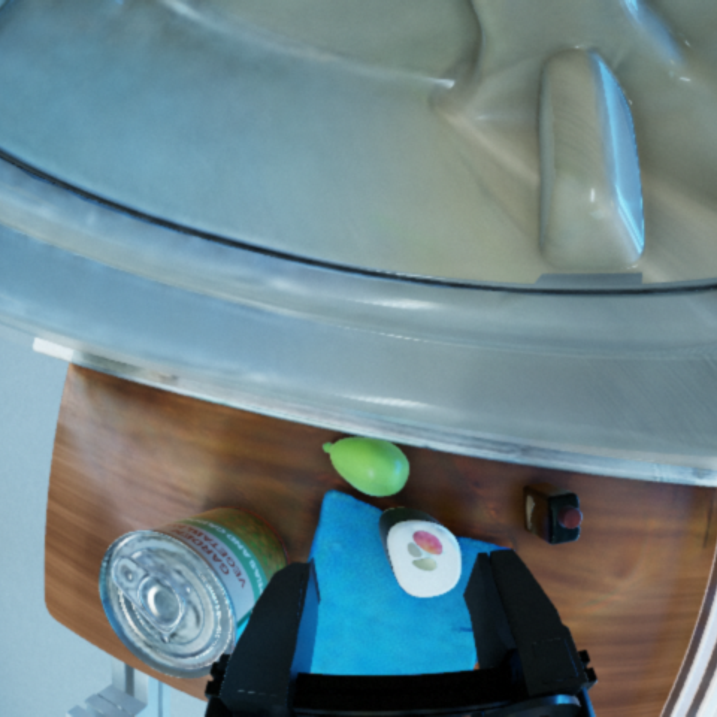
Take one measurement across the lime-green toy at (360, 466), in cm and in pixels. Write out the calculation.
True span ≈ 3.5 cm
Edges: (334, 466), (409, 466)
Apparent span = 409 - 334 = 75 px
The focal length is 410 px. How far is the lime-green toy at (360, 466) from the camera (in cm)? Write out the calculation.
Distance = focal length × true span / apparent span = 410 × 3.5 / 75 = 19.1 cm
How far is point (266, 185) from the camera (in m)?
0.125
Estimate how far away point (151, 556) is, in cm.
13.7
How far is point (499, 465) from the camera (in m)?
0.207
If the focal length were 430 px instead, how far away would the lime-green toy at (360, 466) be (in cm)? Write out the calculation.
Distance = focal length × true span / apparent span = 430 × 3.5 / 75 = 20.1 cm
